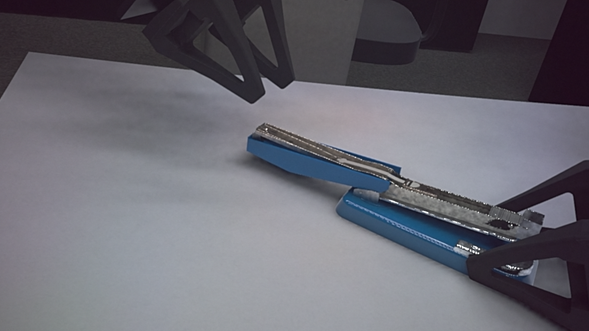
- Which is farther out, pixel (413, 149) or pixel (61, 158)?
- pixel (413, 149)
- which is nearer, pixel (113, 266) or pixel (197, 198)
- pixel (113, 266)
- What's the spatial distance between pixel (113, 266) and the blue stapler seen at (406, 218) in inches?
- 7.5 in
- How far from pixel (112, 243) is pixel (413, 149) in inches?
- 11.0 in
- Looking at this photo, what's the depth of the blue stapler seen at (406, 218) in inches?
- 15.5 in
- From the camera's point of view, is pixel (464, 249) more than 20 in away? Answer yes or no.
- no
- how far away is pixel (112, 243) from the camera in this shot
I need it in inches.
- 13.5 in
